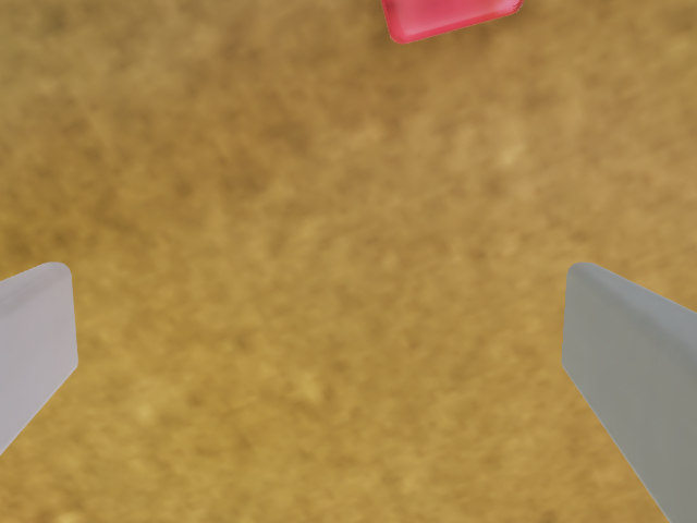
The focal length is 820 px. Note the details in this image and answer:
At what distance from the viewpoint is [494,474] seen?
0.991ft

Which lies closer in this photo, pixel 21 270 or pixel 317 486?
pixel 21 270

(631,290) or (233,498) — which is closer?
(631,290)

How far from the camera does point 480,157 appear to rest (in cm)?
24.8

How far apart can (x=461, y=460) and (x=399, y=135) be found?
12.6cm

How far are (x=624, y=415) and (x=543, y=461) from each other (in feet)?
0.675

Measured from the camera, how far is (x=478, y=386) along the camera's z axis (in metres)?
0.285

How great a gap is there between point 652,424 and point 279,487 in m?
0.229

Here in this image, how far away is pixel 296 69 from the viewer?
0.775ft

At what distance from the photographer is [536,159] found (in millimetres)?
248

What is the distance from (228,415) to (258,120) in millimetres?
109

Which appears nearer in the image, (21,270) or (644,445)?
(644,445)

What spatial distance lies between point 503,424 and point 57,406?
15.9 centimetres

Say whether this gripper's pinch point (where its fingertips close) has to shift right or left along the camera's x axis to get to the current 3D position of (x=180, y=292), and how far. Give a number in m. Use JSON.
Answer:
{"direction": "left", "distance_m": 0.051}

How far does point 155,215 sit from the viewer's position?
0.843 feet

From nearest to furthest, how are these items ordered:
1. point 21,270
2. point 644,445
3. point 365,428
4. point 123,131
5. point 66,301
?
point 644,445 < point 66,301 < point 123,131 < point 21,270 < point 365,428

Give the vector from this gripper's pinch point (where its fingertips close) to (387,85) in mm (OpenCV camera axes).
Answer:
(16, -60, 104)

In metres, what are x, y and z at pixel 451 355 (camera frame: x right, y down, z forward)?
(0.035, 0.032, 0.279)

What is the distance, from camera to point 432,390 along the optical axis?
286 mm

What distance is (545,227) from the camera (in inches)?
10.15

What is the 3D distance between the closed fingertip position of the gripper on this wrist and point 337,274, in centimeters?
13.1

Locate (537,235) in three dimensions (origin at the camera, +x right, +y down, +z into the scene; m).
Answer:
(0.060, -0.008, 0.259)

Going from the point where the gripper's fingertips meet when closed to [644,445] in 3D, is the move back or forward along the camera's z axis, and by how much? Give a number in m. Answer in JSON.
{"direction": "back", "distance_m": 0.037}

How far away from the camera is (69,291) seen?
0.427ft

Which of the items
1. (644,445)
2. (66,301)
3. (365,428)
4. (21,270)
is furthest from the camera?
(365,428)

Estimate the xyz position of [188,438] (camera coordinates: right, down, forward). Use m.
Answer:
(-0.058, 0.064, 0.296)

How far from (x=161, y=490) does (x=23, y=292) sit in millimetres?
211
